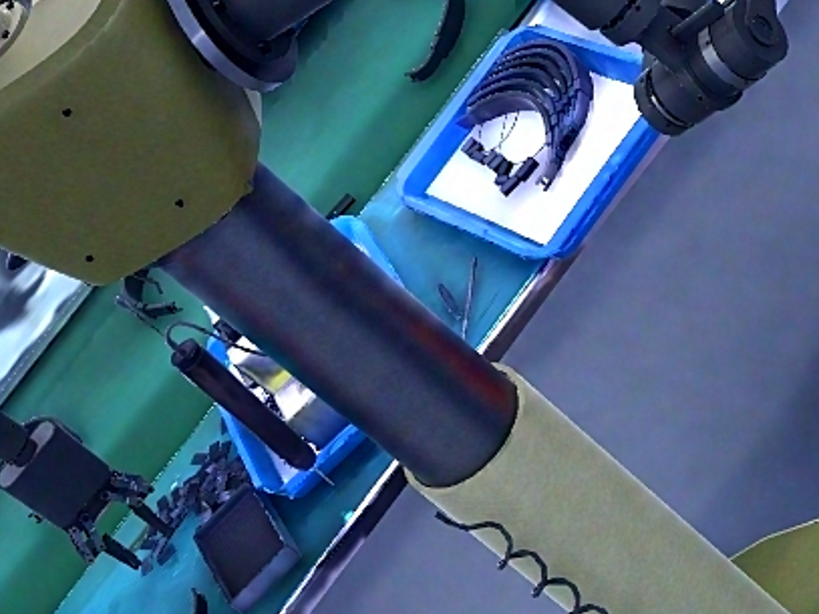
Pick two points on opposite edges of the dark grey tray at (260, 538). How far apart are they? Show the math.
Actual size ≈ 10.5 cm
Edges: (214, 579), (278, 515)
Size in pixels = √((278 - 214)² + (579 - 515)²) = 91 px
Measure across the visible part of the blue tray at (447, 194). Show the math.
Actual size ≈ 27.9 cm
Edges: (469, 234), (607, 46)
Size in pixels = √((607 - 469)² + (234 - 46)²) = 233 px
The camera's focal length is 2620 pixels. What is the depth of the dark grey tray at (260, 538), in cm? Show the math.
Depth = focal length × actual size / size in pixels = 2620 × 10.5 / 91 = 302.3 cm
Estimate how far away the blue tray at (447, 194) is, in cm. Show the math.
Depth = focal length × actual size / size in pixels = 2620 × 27.9 / 233 = 313.7 cm
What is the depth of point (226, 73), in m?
2.206
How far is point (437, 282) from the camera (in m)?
3.129
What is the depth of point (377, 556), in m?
4.227
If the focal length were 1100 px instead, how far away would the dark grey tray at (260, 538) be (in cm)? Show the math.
Depth = focal length × actual size / size in pixels = 1100 × 10.5 / 91 = 126.9 cm
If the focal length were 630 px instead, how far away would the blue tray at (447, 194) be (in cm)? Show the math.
Depth = focal length × actual size / size in pixels = 630 × 27.9 / 233 = 75.4 cm
